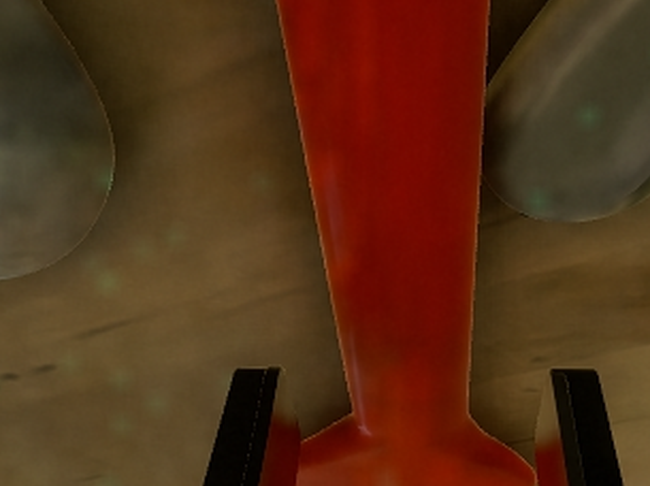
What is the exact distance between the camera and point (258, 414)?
0.090m

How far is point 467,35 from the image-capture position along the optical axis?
6.1 centimetres

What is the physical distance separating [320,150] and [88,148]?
24mm

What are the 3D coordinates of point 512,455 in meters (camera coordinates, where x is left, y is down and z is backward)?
(-0.037, 0.042, -0.125)

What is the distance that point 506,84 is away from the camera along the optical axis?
0.070 metres

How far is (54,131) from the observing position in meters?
0.071

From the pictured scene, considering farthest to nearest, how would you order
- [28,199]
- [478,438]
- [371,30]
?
[478,438], [28,199], [371,30]

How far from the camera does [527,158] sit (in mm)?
75

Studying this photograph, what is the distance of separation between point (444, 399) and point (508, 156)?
4.7 centimetres

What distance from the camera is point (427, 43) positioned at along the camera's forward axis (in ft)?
0.199

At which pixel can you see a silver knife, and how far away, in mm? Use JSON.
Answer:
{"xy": [570, 154], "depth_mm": 74}

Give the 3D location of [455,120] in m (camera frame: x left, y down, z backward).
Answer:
(-0.014, -0.012, -0.067)

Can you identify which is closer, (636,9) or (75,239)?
(636,9)

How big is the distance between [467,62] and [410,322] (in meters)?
0.039

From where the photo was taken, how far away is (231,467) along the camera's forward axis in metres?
0.085

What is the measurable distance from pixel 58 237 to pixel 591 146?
2.64 inches

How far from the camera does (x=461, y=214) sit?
0.253 feet
